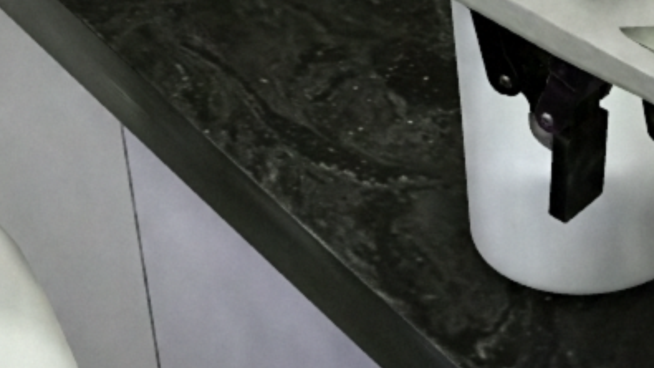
what depth is the spot at (x=214, y=272) at
1.83 meters.

what depth is the spot at (x=217, y=128) at
1.73 meters.

what depth is the spot at (x=485, y=143) at
1.59 meters.

